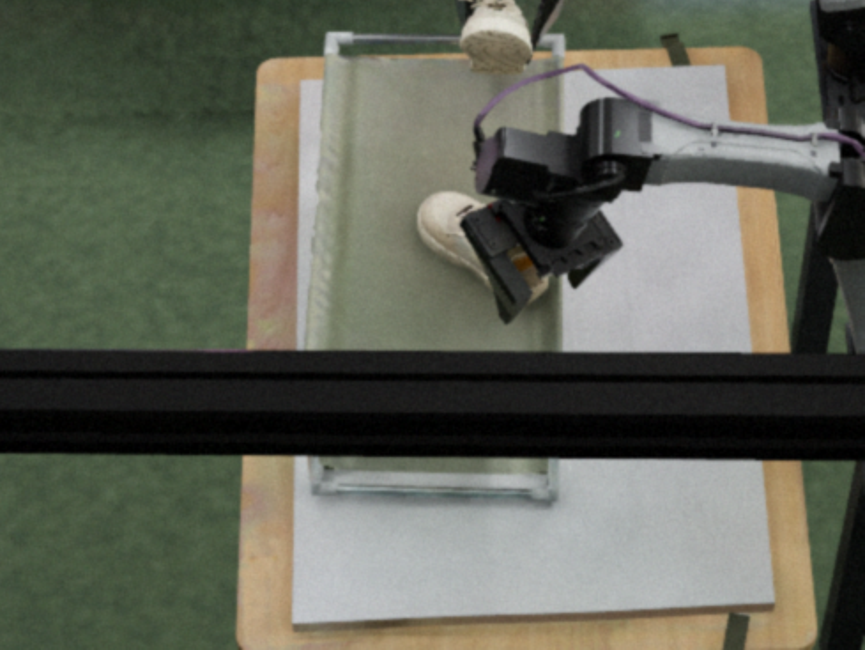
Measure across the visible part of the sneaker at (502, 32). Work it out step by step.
Actual size ≈ 6.9 cm
Opposite edges: (461, 32), (528, 32)
Size in pixels = 528 − 461 = 67 px
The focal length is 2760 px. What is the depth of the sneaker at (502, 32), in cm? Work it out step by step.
Distance = focal length × actual size ÷ size in pixels = 2760 × 6.9 ÷ 67 = 284.2 cm
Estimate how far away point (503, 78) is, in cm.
304.0
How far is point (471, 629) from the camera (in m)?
2.886
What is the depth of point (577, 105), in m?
3.249
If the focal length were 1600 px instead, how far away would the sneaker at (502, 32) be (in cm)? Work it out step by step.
Distance = focal length × actual size ÷ size in pixels = 1600 × 6.9 ÷ 67 = 164.8 cm
